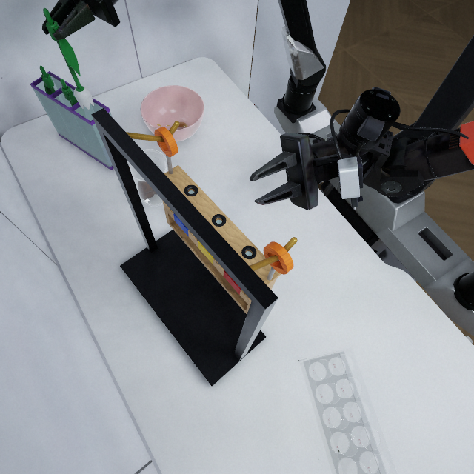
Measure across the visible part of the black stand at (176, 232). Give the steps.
True size ≈ 33.7 cm
Endpoints: (97, 128), (260, 342)
Size in pixels = sqrt((260 - 97)^2 + (342 - 128)^2) = 269 px
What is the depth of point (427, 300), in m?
0.707
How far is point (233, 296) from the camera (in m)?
0.553
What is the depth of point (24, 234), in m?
0.576
